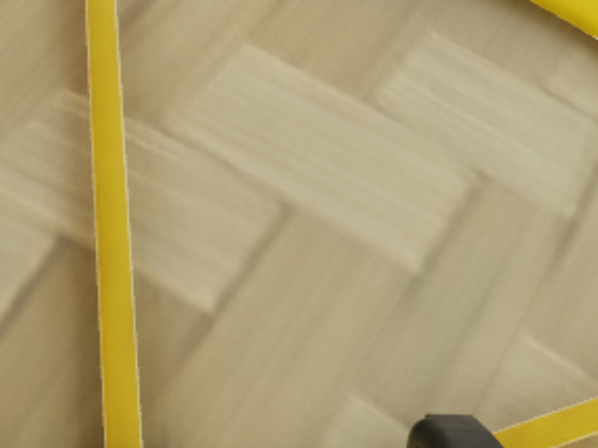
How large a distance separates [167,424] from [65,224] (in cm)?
2.7

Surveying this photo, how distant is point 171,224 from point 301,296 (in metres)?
0.017

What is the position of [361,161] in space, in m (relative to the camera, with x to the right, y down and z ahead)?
(0.007, -0.007, 0.170)

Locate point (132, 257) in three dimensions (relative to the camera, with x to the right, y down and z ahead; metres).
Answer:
(-0.018, 0.004, 0.158)

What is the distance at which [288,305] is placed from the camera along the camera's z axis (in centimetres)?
15.7

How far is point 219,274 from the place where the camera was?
6.21 inches

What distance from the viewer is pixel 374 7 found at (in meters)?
0.187

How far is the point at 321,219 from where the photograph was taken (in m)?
0.164

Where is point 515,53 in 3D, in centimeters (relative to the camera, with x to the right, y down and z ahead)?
(2.8, -2.2, 18.7)

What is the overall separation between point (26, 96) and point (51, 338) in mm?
34

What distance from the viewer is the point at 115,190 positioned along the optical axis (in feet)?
0.518

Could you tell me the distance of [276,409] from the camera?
0.150 m

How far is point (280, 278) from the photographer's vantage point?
15.9 cm

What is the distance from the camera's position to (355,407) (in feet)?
0.497

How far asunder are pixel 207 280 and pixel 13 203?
2.4 cm

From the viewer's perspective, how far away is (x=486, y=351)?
0.159 meters
